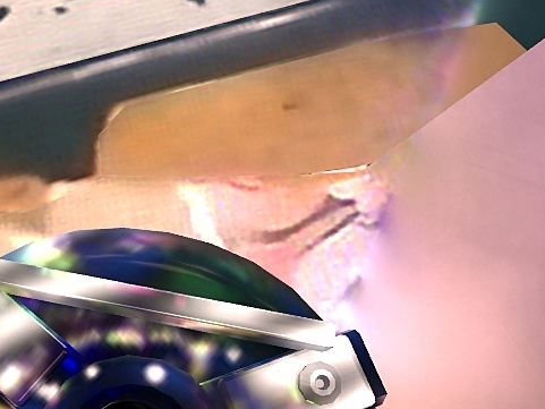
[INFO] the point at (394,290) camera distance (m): 0.193
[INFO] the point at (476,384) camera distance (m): 0.188
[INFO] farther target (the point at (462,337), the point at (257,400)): point at (462,337)
